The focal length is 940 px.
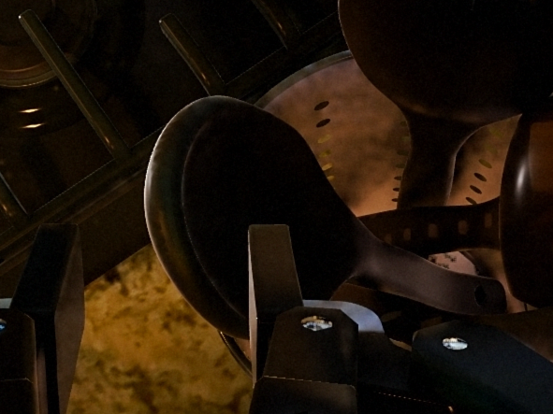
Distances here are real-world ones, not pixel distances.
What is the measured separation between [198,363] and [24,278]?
0.307 meters

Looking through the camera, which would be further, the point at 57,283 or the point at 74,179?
the point at 74,179

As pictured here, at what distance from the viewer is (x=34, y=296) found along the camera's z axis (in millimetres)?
140

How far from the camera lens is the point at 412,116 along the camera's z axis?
12.08 inches

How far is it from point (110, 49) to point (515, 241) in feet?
1.015

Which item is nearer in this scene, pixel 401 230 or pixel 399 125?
pixel 399 125

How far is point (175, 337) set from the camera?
1.482 ft

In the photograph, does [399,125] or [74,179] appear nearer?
[399,125]

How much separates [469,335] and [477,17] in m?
0.128

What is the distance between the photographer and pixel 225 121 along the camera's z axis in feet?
0.861

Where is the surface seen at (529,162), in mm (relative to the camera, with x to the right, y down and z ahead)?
(70, -12, 270)

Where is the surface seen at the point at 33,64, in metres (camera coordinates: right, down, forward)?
(-0.132, -0.078, 0.506)

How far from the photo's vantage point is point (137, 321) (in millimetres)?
456

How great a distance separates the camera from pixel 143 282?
461mm

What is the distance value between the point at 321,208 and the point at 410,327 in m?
0.046

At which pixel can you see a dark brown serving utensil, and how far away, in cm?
[441, 92], 27.6 cm

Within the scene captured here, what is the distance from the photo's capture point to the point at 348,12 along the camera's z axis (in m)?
0.259

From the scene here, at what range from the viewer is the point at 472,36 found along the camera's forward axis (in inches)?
9.62
